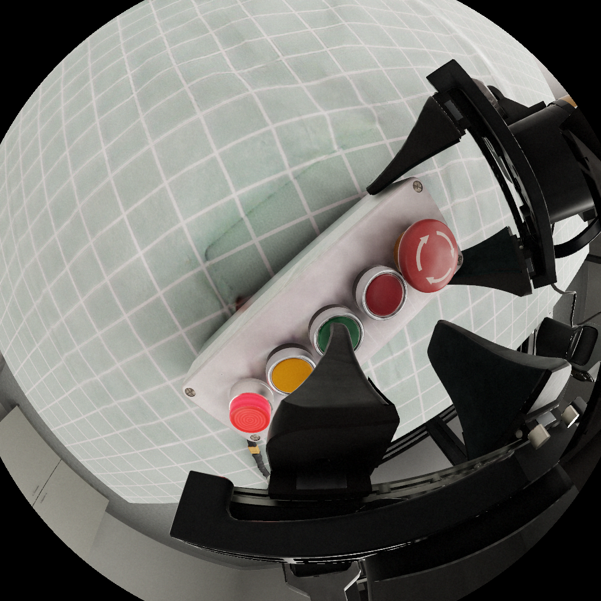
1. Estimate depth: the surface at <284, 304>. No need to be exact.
0.12 m
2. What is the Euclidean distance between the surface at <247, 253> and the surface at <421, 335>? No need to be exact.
0.18 m
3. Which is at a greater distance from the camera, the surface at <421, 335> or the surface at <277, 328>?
the surface at <421, 335>
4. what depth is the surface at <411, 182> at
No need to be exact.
0.11 m
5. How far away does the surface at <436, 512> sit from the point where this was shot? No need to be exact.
0.02 m
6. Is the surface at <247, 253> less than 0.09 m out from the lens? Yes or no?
no
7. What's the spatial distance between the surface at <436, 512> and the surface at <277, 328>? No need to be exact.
0.11 m
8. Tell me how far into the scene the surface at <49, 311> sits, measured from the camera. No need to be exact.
0.15 m
